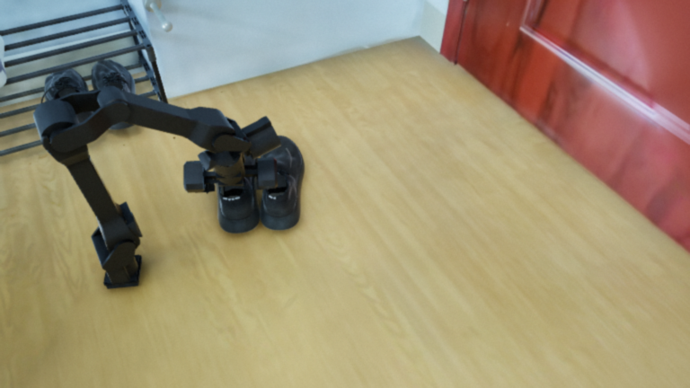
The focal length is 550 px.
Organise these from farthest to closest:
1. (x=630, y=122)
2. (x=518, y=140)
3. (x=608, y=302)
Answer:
(x=518, y=140)
(x=630, y=122)
(x=608, y=302)

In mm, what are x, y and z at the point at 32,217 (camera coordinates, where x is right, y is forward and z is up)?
(-677, 1202, -52)

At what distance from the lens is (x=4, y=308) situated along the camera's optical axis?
104.7 cm

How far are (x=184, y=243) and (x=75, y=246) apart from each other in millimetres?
223

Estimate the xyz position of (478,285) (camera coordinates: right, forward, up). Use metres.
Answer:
(0.267, 1.111, -0.183)

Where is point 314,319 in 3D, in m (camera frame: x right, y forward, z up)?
(-0.059, 1.048, -0.237)

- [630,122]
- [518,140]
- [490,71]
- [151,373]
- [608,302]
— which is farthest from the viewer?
[490,71]

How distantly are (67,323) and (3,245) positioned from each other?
0.868ft

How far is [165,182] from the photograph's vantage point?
4.215 ft

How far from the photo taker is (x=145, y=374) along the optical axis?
3.165ft

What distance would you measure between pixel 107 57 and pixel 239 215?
48.9 cm

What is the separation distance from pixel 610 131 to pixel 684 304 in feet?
1.303

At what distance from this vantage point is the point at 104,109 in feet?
2.685

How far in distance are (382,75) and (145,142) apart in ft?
2.224

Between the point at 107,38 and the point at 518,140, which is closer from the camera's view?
the point at 107,38

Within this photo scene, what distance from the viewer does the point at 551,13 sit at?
1276mm

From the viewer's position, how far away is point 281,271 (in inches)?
44.13

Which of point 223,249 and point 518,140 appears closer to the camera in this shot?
point 223,249

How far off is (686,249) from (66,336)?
125.3 centimetres

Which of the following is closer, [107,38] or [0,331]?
[0,331]

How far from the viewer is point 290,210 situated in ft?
3.870

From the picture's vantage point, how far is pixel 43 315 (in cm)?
103.8

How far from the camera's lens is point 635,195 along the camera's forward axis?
4.085 ft
